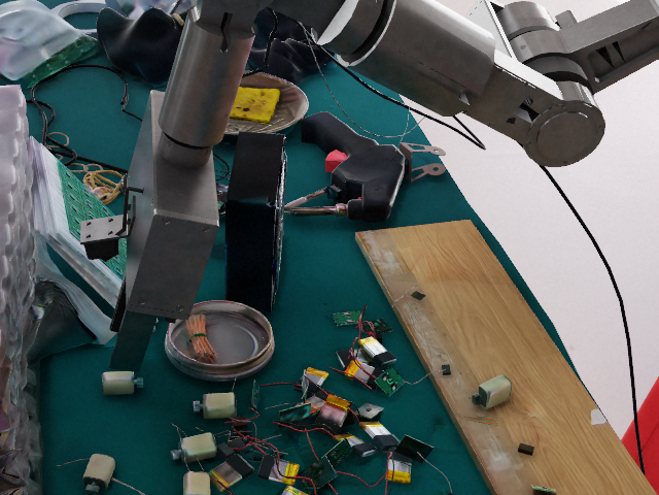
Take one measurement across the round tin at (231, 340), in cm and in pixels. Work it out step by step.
Physical size ≈ 9.0 cm
Endpoints: (164, 340), (273, 340)
Size in pixels = 273 - 164 = 109 px
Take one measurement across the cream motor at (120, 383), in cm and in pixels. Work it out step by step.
Physical size ≈ 3.3 cm
Endpoints: (100, 383), (143, 383)
Size in pixels = 143 - 100 = 43 px
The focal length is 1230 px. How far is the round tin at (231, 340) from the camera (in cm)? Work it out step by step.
Distance = focal length × physical size / size in pixels = 1230 × 9.0 / 109 = 101.6 cm
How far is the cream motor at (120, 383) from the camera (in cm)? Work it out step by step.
Distance = focal length × physical size / size in pixels = 1230 × 3.3 / 43 = 94.4 cm
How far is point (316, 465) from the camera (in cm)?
91.4
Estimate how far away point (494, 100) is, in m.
0.92
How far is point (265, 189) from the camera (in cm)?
103.1
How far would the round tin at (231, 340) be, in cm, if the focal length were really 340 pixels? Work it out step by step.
Distance = focal length × physical size / size in pixels = 340 × 9.0 / 109 = 28.1 cm
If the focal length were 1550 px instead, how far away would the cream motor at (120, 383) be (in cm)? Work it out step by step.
Distance = focal length × physical size / size in pixels = 1550 × 3.3 / 43 = 119.0 cm
